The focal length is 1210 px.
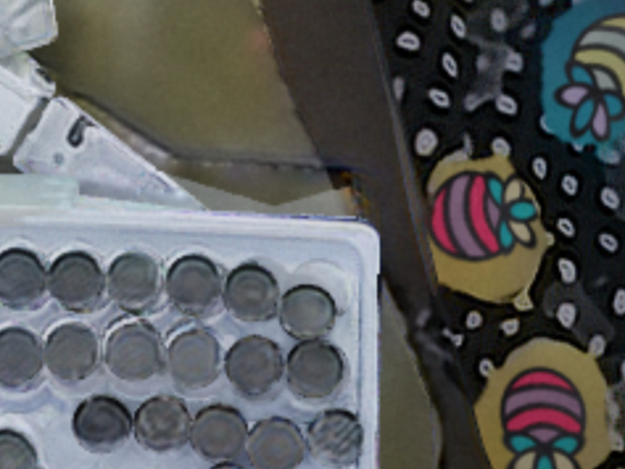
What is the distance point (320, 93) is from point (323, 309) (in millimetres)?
58

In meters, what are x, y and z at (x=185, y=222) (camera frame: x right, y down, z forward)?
(-0.025, -0.002, 0.241)

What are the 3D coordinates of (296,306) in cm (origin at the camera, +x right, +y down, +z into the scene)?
(-0.3, 1.4, 23.7)

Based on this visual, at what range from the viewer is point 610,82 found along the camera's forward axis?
0.866 ft

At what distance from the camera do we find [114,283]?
0.24 meters

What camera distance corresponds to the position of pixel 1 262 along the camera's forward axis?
0.776 ft

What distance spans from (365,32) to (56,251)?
3.45 inches

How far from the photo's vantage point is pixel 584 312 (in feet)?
0.87

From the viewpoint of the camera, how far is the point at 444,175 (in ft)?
0.83

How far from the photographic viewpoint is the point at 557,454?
258 mm

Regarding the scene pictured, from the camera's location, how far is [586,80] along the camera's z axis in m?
0.26

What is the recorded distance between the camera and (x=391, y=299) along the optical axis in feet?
0.87

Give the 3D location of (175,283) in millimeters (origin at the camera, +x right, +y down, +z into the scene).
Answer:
(-27, 10, 238)

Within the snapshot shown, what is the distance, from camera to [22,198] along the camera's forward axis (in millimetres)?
241
